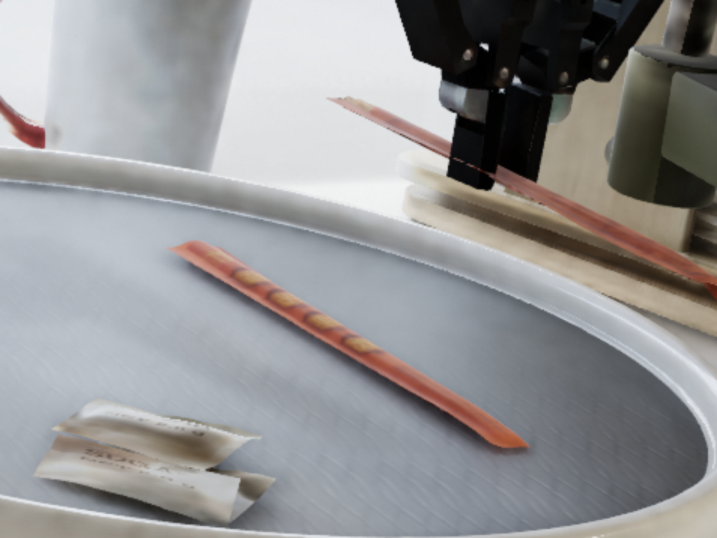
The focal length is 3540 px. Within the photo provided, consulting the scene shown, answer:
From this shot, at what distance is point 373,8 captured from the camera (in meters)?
2.09

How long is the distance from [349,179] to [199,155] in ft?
0.47

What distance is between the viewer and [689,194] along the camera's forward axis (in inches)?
39.67

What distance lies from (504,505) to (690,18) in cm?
22.6

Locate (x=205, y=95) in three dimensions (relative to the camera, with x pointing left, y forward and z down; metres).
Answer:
(0.066, 1.532, -0.075)

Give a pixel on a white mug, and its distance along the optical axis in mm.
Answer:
(145, 54), 1512 mm

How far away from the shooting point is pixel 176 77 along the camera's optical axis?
4.984 ft

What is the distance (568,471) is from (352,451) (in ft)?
0.26

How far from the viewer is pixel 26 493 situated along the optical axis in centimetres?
109.7

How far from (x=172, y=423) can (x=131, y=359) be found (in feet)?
0.32

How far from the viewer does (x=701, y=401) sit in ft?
4.31

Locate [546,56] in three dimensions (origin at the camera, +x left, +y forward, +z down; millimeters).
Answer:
(-70, 1312, -79)

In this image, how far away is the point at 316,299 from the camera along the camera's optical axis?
137.0cm

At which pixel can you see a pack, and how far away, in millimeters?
[614, 232], 1249 millimeters

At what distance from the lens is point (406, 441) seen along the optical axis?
1217 mm

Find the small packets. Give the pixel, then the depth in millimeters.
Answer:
(172, 436), 1151 millimeters

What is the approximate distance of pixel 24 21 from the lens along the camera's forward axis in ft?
6.18
